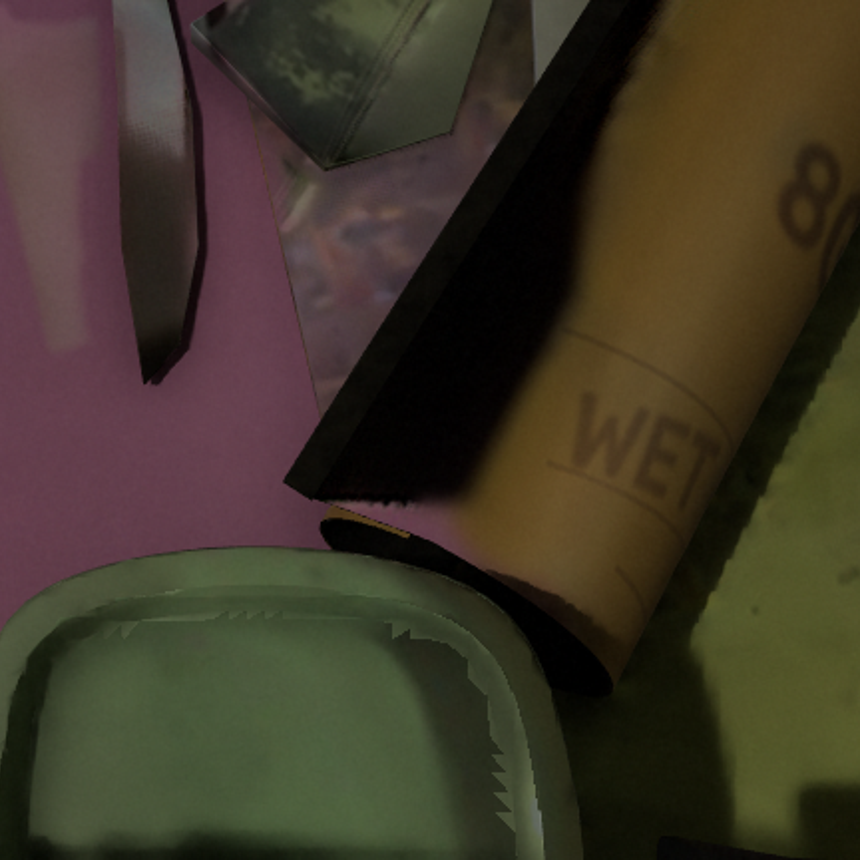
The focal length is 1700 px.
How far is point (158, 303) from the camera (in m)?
0.328
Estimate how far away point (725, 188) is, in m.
0.277
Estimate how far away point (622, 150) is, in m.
0.282
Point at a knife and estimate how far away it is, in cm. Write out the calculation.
Location: (170, 192)
Edges: (119, 192), (195, 189)
Size in pixels = sqrt((195 - 119)^2 + (192 - 189)^2) = 76 px
Real size ≈ 1.5 cm
Distance from the camera = focal length * real size / size in pixels = 1700 * 1.5 / 76 = 33.6 cm
